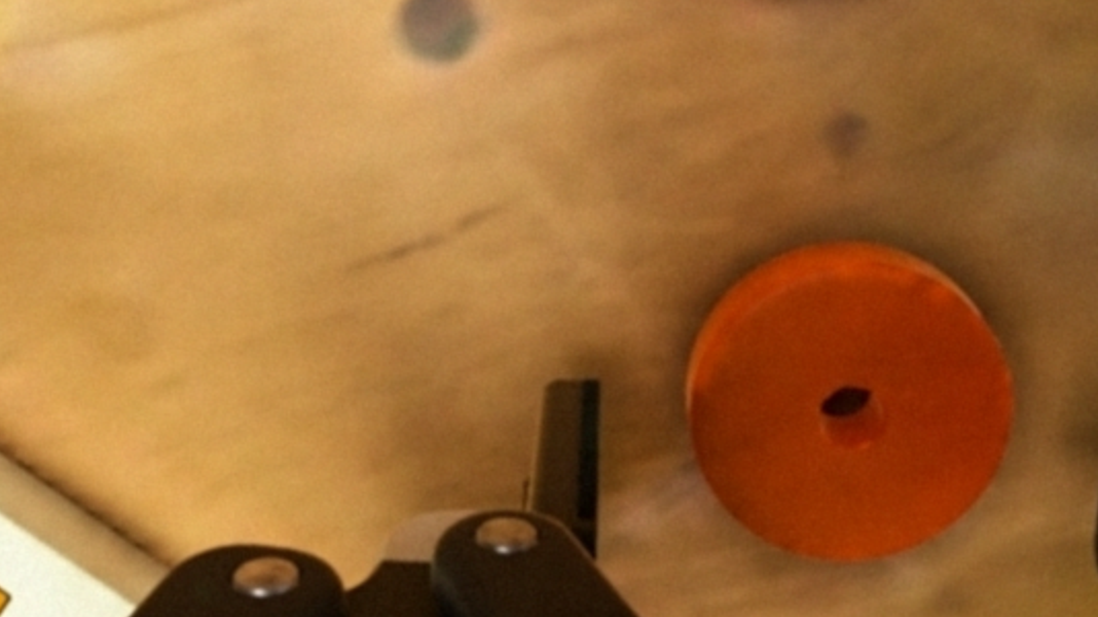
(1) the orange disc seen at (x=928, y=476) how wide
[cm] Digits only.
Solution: 3.8
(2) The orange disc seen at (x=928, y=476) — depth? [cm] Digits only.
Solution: 17.2
